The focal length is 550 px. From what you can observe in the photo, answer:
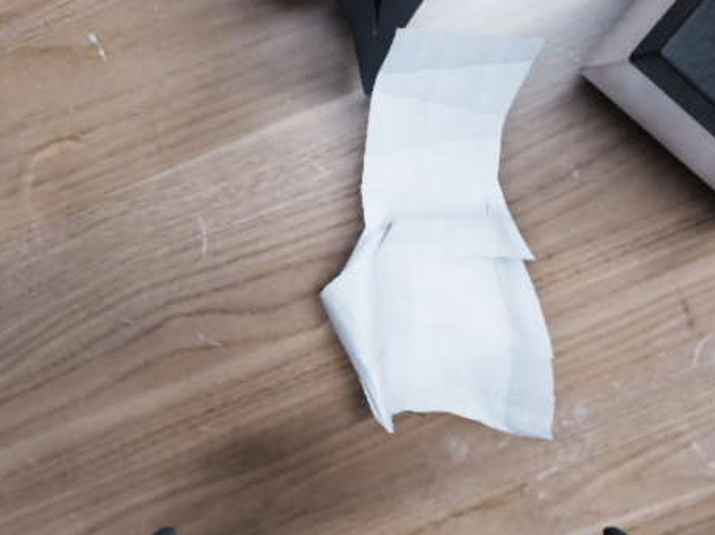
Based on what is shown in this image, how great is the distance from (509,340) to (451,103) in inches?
4.79

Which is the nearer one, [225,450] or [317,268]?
[317,268]

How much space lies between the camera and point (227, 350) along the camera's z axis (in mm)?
306

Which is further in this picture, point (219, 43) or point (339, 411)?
point (339, 411)

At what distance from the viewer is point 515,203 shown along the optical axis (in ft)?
0.91

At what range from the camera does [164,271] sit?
29.5cm

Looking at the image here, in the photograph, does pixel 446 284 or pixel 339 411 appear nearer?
pixel 446 284

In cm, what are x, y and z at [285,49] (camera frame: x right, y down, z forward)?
(-3.4, -10.5, 25.9)

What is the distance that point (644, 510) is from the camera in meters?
0.33

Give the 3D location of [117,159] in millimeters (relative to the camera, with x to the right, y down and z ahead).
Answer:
(-120, -55, 278)

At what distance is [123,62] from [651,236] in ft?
0.91

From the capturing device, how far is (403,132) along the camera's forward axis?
9.42 inches

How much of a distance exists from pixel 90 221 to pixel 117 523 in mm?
182

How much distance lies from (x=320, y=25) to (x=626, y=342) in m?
0.23

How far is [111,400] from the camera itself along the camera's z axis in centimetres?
31.8

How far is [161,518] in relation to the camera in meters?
0.34

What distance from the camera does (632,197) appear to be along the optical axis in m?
0.27
